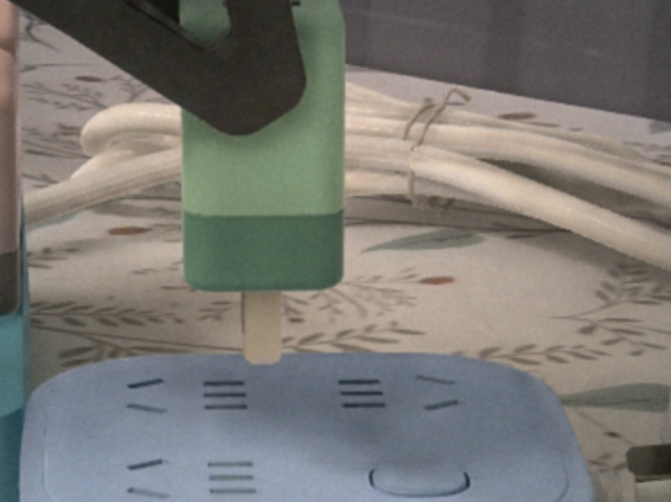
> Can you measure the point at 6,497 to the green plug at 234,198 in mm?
Approximately 94 millimeters.
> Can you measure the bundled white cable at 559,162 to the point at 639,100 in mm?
Approximately 199 millimeters.
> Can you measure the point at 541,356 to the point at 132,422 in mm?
Approximately 157 millimeters.
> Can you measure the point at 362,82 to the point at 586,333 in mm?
Approximately 233 millimeters.
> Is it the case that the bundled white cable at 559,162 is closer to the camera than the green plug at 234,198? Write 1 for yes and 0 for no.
0
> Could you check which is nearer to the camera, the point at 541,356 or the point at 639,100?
The point at 541,356.
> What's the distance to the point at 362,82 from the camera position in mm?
Approximately 933 millimeters.
